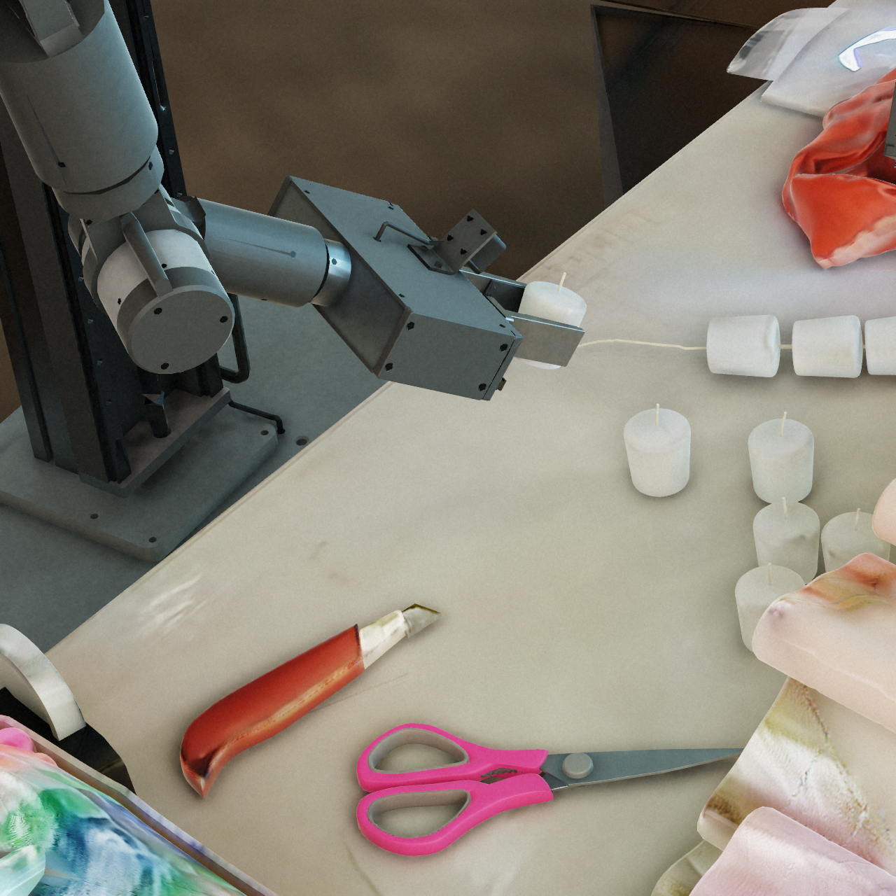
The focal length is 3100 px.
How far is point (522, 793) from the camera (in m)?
1.636
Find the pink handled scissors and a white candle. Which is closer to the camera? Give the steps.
Pink handled scissors: at (461, 776), depth ≈ 165.2 cm
White candle: at (736, 341), depth ≈ 187.9 cm
Depths: 165.2 < 187.9
Answer: pink handled scissors
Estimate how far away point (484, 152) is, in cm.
342.5
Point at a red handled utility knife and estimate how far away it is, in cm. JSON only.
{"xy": [356, 646], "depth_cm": 173.2}
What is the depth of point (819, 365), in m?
1.873
